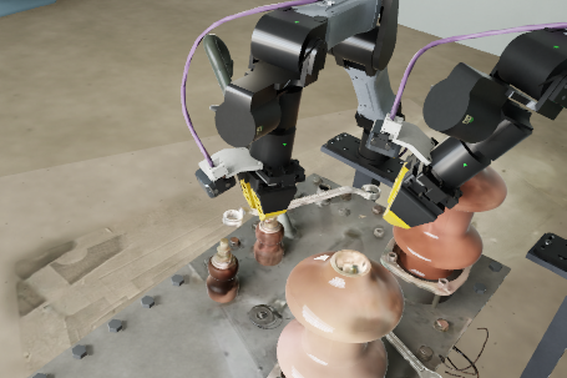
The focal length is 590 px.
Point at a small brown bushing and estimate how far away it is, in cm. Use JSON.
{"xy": [222, 277], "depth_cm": 86.9}
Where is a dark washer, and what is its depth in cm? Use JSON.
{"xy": [253, 312], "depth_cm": 88.3}
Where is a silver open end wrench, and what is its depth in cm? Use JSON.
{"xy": [391, 338], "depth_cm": 86.1}
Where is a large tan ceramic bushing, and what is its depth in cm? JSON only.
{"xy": [348, 328], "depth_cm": 60.4}
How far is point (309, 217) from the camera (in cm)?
108.0
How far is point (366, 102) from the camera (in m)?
1.06
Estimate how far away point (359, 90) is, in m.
1.02
